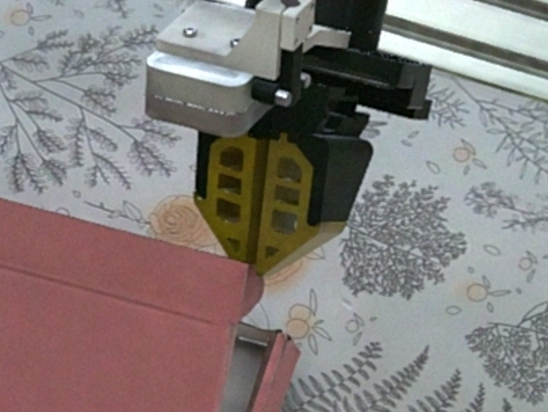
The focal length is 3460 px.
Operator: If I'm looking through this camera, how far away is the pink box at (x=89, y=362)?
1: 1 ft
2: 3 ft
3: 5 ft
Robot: 3: 5 ft
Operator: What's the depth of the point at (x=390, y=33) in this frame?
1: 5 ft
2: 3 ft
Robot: 1: 5 ft
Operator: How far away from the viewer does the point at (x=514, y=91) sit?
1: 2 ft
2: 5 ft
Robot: 2: 5 ft
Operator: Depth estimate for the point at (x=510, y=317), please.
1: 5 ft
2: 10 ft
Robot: 1: 5 ft
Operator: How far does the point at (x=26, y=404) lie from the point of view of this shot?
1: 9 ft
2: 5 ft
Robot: 2: 5 ft
